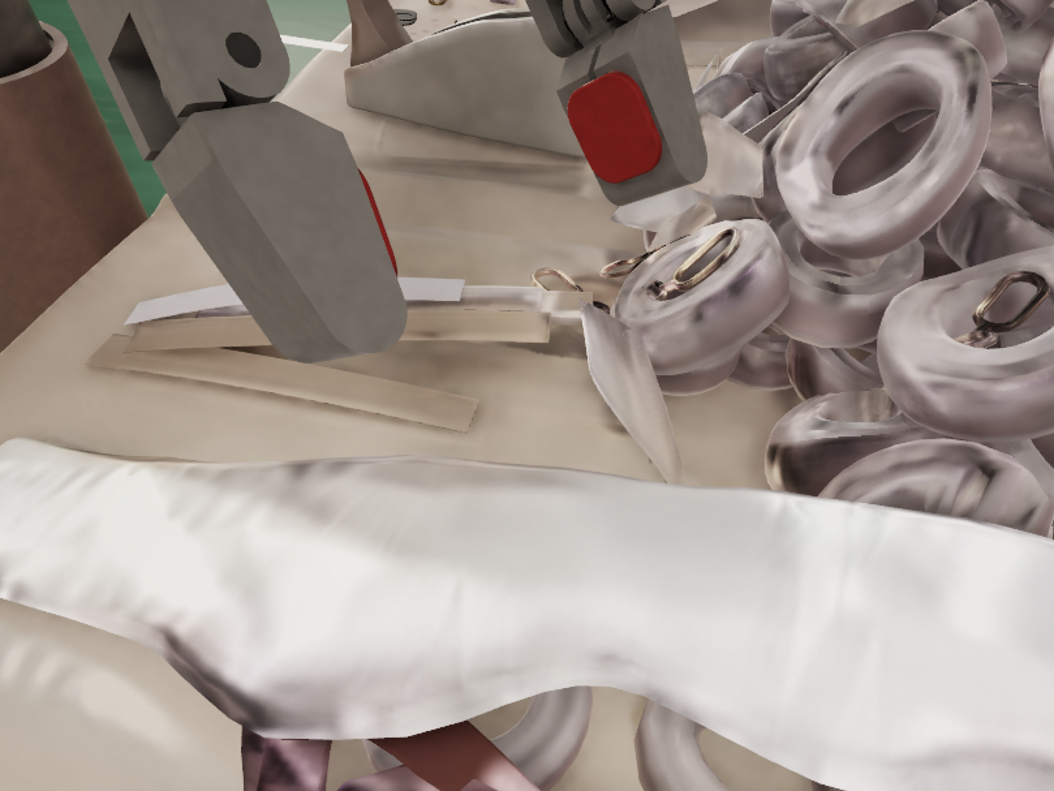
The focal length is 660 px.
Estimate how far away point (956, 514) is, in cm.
21.1
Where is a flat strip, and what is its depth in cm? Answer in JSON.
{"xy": [470, 293], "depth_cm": 36.2}
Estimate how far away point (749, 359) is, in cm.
36.4
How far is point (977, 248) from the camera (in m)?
0.284
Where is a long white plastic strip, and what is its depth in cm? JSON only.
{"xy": [766, 643], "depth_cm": 18.7}
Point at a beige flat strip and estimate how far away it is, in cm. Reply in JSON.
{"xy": [313, 388], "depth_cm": 33.6}
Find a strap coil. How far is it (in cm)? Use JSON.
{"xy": [738, 287], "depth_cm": 28.2}
